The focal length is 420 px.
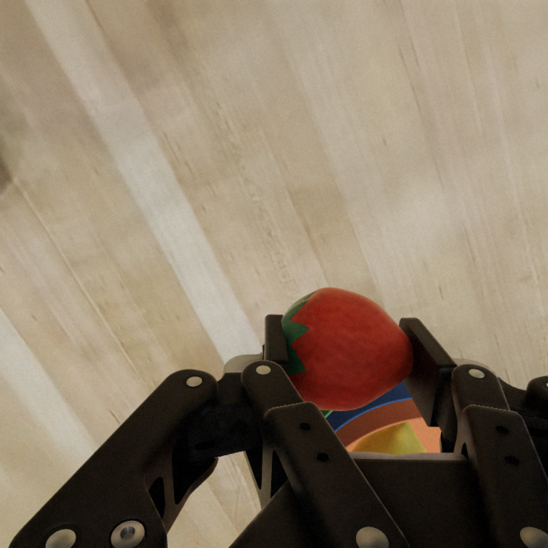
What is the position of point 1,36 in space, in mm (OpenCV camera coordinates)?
(-133, -116, 207)

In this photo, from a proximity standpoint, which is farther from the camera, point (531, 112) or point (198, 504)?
point (198, 504)

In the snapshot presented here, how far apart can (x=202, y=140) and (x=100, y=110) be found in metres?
0.053

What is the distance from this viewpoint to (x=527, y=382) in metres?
0.275

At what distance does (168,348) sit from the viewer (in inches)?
10.37

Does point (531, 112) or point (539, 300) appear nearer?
point (531, 112)

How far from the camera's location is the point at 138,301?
0.830ft

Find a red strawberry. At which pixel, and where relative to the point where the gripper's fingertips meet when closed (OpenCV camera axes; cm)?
[322,344], offset (-1.0, -0.2, -3.2)

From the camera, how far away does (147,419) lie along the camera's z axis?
95mm

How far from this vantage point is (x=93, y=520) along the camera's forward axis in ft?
0.230

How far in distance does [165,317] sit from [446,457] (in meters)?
0.195

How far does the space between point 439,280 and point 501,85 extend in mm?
107

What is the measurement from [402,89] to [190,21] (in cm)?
11.1

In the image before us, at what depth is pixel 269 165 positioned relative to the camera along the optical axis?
0.228 meters

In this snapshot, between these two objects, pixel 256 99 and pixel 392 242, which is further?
pixel 392 242

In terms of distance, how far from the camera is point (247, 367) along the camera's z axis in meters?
0.117

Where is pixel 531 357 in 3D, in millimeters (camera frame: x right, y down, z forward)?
(164, 53, 269)

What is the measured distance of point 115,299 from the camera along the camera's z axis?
0.252 metres
